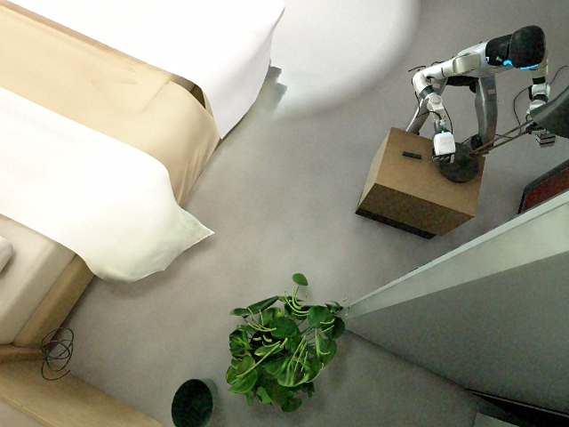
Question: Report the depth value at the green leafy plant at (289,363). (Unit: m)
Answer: 1.34m

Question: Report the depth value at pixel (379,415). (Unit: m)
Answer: 1.72m

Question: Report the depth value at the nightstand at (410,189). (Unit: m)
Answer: 1.62m

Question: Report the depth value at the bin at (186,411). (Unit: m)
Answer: 1.60m

